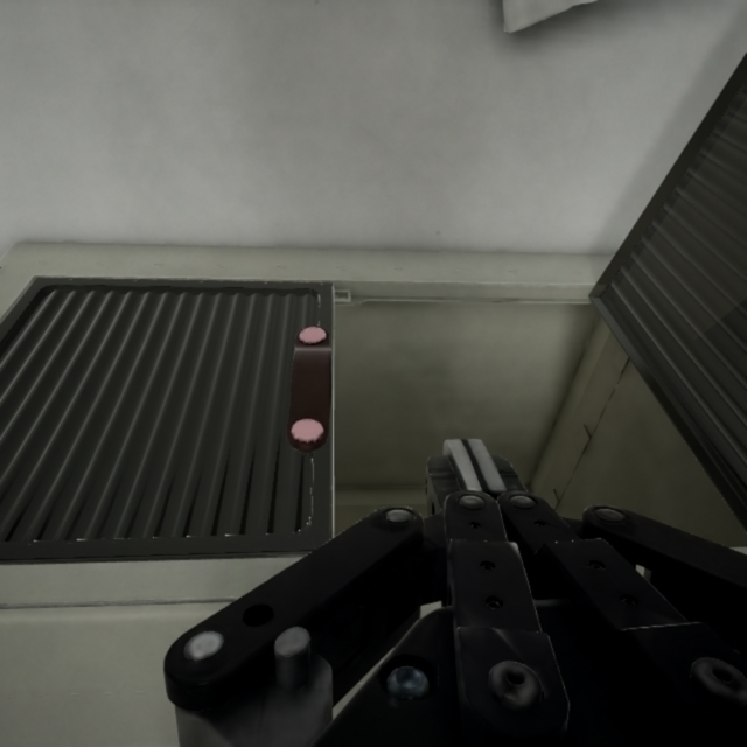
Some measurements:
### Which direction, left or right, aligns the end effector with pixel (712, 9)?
Right

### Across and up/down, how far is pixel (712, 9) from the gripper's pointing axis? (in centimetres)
Right: 18.0 centimetres, then up: 20.0 centimetres

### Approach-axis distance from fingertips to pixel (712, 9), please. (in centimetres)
Approximately 18.8 centimetres

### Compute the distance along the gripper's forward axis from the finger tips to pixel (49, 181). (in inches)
Approximately 8.9 inches

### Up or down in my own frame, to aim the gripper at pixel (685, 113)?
Up

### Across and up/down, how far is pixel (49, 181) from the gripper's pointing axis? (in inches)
Left: 9.2 inches, then up: 4.2 inches

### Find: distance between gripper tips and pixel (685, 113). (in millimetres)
Approximately 321 millimetres

